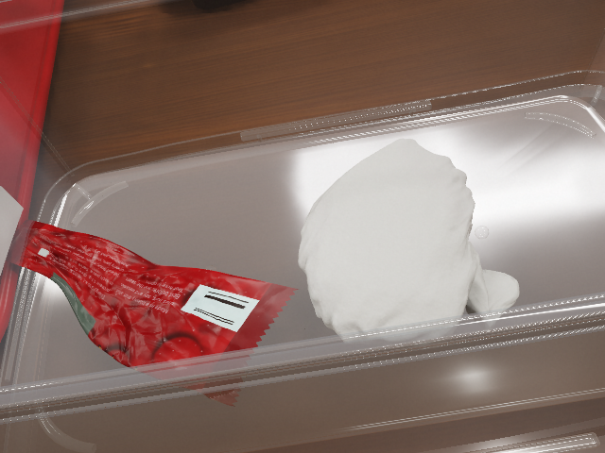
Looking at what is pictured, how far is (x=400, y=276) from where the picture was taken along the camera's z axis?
20.0cm

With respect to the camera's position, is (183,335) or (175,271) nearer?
(183,335)

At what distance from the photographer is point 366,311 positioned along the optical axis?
0.20 metres

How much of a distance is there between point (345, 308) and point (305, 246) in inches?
1.46

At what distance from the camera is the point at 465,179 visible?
0.24 m

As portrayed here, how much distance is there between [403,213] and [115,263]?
13.1 cm

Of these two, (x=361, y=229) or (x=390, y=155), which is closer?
(x=361, y=229)

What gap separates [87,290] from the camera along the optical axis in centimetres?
23.4

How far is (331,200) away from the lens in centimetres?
23.6

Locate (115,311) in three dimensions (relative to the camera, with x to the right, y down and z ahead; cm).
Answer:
(-8.0, 3.7, 22.6)

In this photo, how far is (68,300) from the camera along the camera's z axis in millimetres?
231

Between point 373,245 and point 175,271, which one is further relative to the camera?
point 175,271

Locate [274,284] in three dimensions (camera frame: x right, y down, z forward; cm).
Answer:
(-1.2, 2.5, 22.5)

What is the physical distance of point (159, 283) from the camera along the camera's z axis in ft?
0.75

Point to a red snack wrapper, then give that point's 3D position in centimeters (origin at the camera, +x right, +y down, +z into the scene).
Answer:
[181,303], at (-5.0, 3.2, 22.1)

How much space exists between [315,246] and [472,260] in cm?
6.4

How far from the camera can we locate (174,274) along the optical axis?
232 mm

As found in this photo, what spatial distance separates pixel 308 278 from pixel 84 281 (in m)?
0.10
